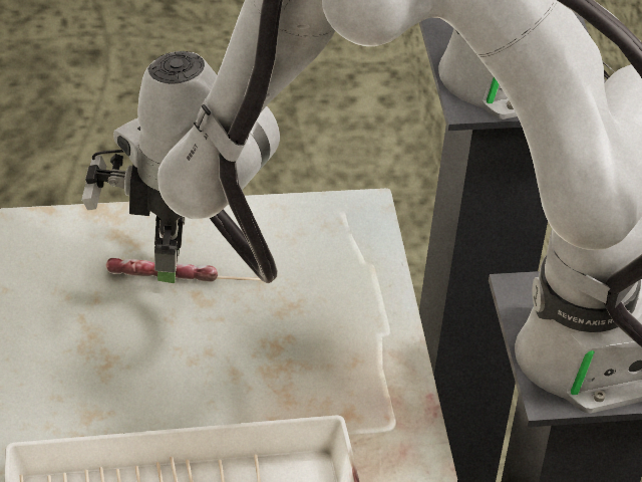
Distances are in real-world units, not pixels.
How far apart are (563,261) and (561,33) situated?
0.300m

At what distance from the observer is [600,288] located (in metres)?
2.428

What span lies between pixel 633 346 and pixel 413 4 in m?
0.530

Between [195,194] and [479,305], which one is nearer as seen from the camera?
[195,194]

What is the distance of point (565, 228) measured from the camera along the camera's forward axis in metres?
2.296

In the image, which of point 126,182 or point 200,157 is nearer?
point 200,157

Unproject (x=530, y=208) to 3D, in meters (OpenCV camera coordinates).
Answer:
(0.304, -0.047, 3.101)

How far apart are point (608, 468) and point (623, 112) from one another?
56.5 cm

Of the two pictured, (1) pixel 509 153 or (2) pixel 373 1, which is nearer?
(2) pixel 373 1

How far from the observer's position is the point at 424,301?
3382mm

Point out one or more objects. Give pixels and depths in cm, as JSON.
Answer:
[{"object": "meat skewer", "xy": [194, 271], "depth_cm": 284.6}]

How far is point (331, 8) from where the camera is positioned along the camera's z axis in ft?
7.429

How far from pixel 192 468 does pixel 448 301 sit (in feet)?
2.341

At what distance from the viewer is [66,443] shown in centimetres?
259.1

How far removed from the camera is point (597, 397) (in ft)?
8.333

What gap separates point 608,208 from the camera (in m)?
2.264

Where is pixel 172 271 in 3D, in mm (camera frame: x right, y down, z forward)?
(-194, 40, 2772)

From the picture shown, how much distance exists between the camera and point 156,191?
270.1cm
